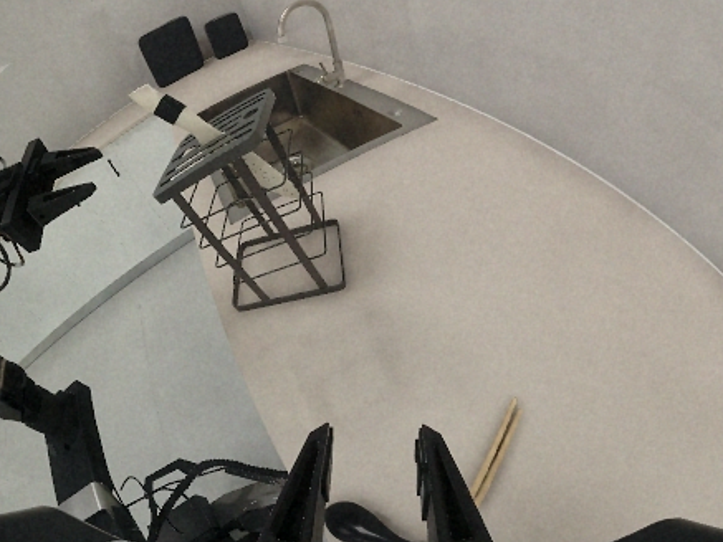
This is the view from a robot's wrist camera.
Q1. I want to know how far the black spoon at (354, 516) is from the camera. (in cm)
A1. 23.4

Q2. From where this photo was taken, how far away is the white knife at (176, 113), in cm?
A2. 25.0

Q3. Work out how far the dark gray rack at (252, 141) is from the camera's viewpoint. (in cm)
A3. 24.5

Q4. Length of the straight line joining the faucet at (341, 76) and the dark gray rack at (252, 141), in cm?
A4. 68.7

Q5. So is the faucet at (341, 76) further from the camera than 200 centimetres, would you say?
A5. no

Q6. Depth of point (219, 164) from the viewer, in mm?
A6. 253

